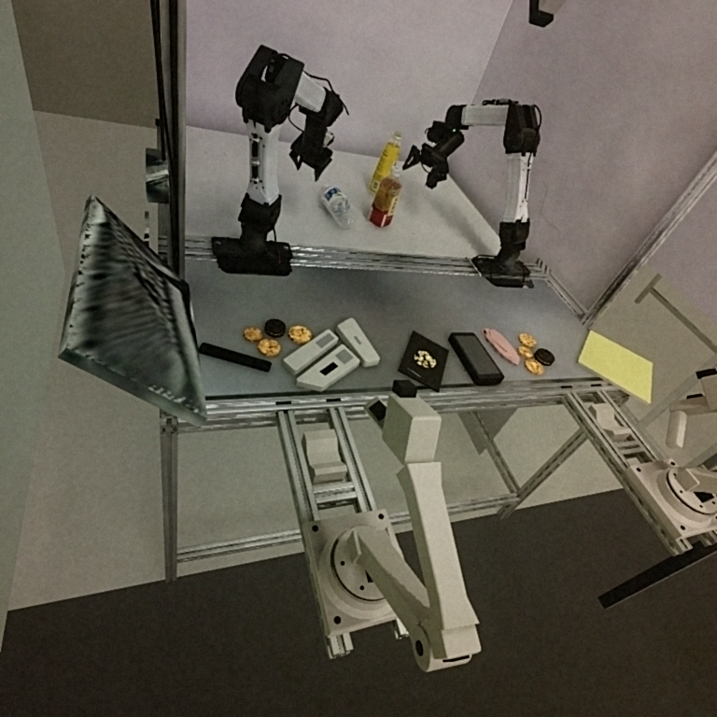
### Guess how far the dark booklet at x=427, y=363 is from the lens. Answer in cm. Answer in a sentence.
I'd say 106.7 centimeters.

### What's nearer the camera in this picture, the pink pouch at x=508, y=353 or the wide white block at x=346, y=363? Answer in a sentence.
I'd say the wide white block.

### Looking at this photo, what's the depth of the yellow notepad at x=619, y=371? Answer in cm. Tell me briefly.
Estimated at 125.6 centimeters.

### Determine the additional camera distance of the point at x=655, y=413 over the long white block at x=316, y=350. Answer in cm. Tell me briefly.
108.6 centimeters farther.

### If you measured straight from the yellow notepad at x=619, y=371 to the long white block at x=316, y=350 with a ruler, what would you get? Answer in cm. Answer in a sentence.
That's roughly 84.0 centimeters.

### Check if the thick white block at x=346, y=329 is closer to camera than the point at x=710, y=217. True or false?
True.

### What's the distance to the black rectangular slab at x=476, y=367 from the camera position? Answer in cm. Tell me briefly.
Around 108.1 centimeters.

